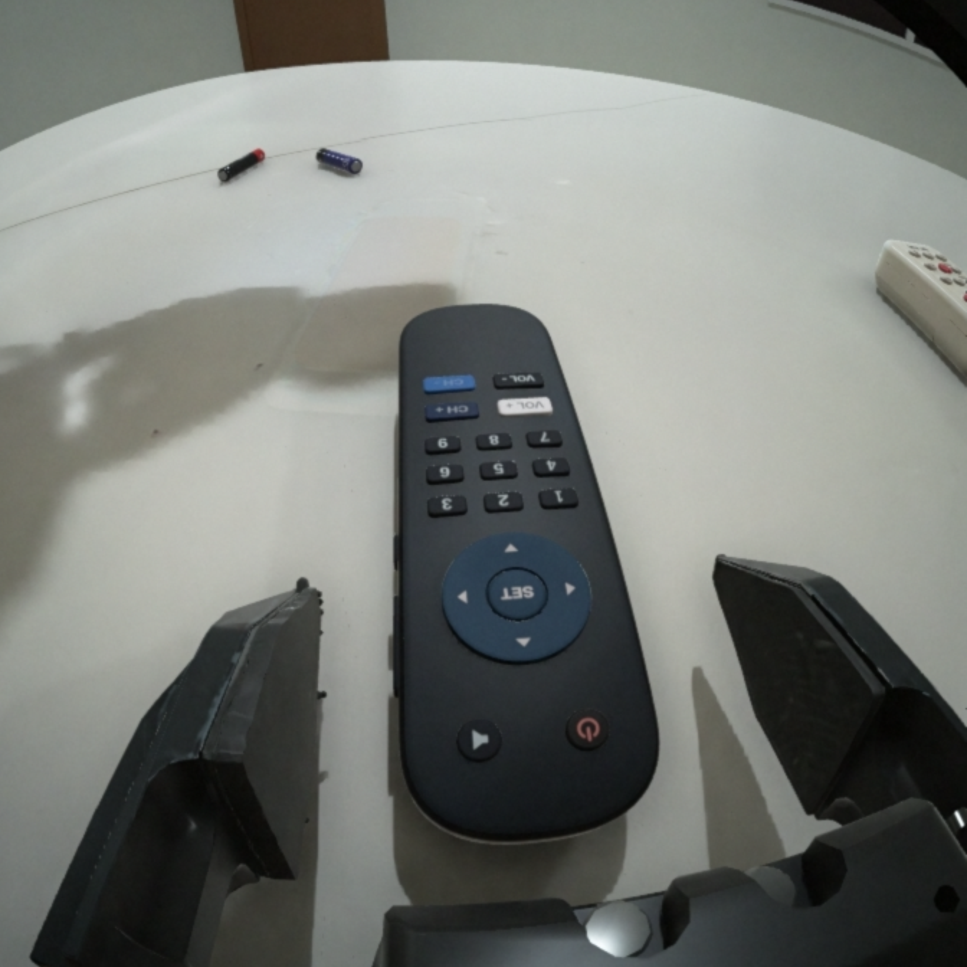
In reality, the black remote control seen at [504, 727] is 4.2 centimetres wide.
From where the picture was taken, the black remote control seen at [504, 727] is about 8.2 centimetres away.
